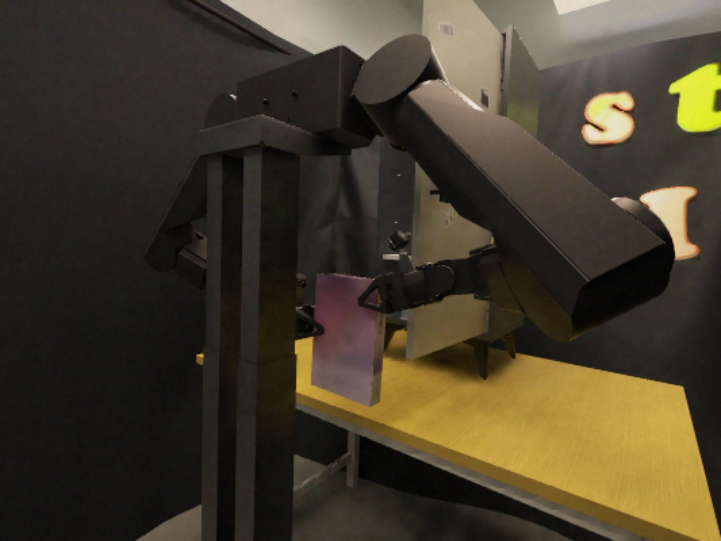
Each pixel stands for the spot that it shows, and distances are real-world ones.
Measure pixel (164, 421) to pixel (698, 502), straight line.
157.5 centimeters.
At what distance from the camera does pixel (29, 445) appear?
115.2 centimeters.
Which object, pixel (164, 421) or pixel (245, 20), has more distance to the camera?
Pixel (245, 20).
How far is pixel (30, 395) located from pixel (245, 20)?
168.5 centimeters.
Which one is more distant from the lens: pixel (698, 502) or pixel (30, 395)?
Pixel (30, 395).
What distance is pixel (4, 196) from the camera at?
107.2 centimeters.
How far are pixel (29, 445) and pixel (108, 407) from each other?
21.3 centimeters.
